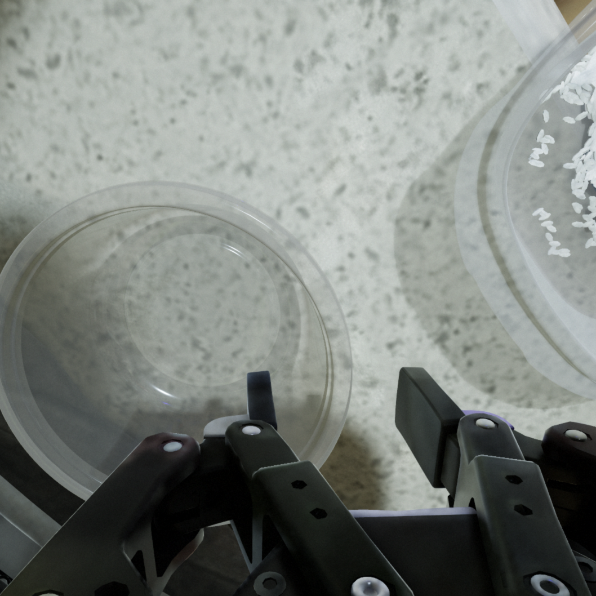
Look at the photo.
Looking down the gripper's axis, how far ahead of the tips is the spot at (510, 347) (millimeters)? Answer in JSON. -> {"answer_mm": 79}
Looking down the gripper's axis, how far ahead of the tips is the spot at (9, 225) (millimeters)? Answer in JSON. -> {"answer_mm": 105}
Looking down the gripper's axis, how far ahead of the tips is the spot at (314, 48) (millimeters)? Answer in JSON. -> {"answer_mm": 86}
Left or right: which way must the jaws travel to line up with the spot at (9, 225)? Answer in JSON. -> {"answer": "left"}
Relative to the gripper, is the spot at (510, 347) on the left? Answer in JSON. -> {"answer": false}
